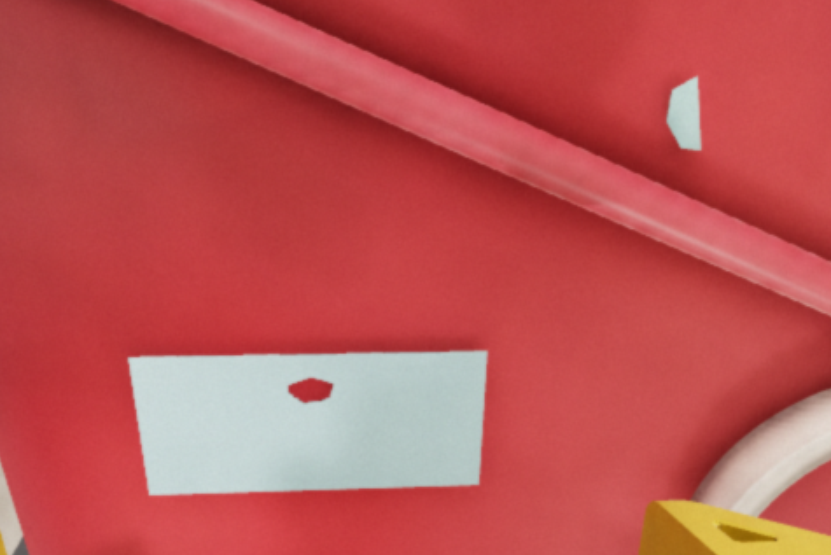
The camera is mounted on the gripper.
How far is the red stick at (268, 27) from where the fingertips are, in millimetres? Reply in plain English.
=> Distance is 67mm.
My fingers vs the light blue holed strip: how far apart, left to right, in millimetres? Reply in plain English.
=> Approximately 18mm left.
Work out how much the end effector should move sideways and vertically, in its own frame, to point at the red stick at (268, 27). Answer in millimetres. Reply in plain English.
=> It's 7mm left and 60mm up.
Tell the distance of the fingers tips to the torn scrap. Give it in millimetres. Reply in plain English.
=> About 78mm.
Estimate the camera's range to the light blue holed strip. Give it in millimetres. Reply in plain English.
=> Estimated at 123mm.
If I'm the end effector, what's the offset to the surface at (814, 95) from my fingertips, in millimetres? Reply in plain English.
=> I'd say 75mm right, 49mm up and 38mm forward.
